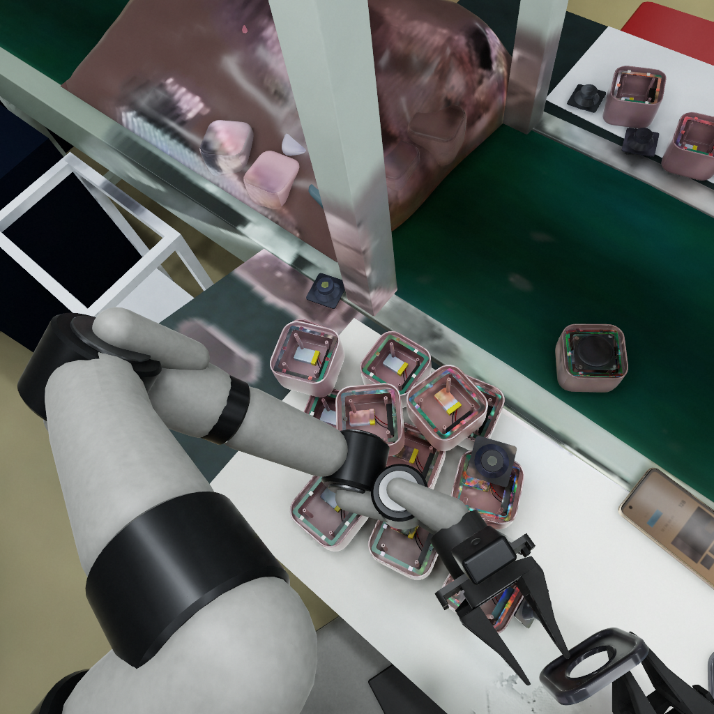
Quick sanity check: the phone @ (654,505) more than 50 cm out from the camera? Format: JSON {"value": true}
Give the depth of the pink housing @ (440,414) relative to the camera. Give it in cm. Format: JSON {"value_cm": 76.9}
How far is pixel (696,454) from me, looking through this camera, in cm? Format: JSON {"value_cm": 77.4}
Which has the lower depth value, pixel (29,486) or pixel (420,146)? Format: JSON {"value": "pixel (420,146)"}
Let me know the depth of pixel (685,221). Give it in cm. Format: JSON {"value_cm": 91.9}
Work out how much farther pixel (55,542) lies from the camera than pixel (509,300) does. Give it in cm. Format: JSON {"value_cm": 67.9}
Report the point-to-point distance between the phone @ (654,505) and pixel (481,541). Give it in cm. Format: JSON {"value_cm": 38.6}
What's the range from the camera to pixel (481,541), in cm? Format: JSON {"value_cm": 47.3}
